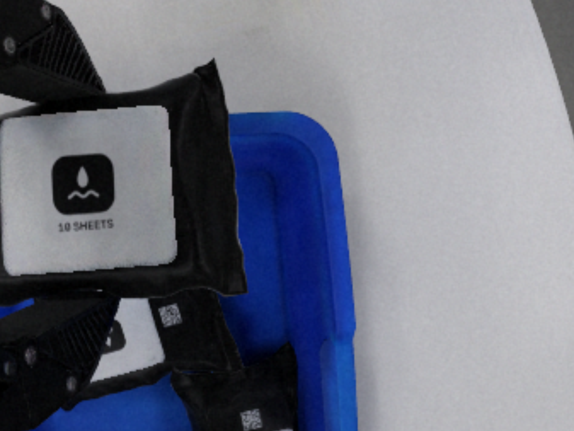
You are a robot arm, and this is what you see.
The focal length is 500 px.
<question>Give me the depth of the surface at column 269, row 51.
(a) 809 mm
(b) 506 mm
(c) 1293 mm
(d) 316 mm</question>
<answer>d</answer>
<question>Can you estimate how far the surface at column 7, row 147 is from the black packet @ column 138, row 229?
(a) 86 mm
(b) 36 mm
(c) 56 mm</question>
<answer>c</answer>
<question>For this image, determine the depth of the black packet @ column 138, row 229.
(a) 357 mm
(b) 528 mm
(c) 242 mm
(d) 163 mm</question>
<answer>d</answer>
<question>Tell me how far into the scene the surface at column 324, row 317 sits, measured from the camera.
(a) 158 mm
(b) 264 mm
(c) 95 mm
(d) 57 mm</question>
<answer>b</answer>
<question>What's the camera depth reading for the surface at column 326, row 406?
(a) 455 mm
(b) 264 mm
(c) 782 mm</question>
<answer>b</answer>
